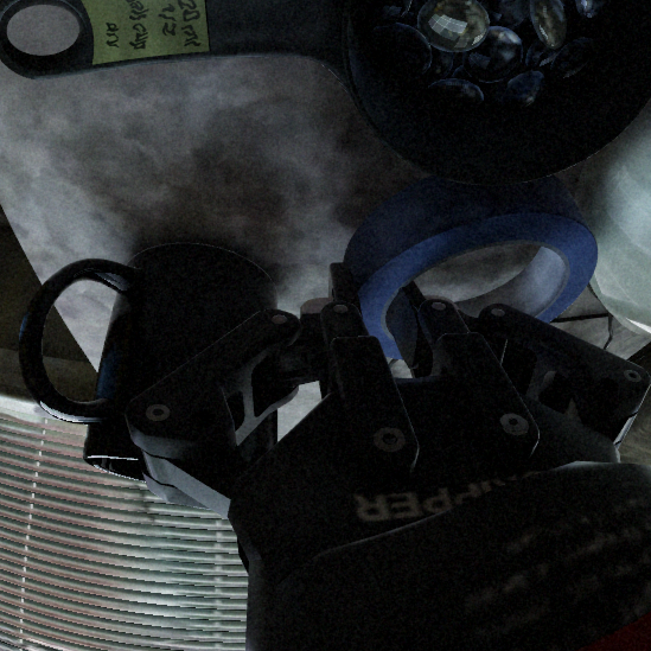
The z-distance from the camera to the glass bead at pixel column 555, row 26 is 0.073 meters.
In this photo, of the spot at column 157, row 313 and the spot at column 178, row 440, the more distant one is the spot at column 157, row 313.
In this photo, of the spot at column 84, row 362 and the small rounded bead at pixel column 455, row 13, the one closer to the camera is the small rounded bead at pixel column 455, row 13.
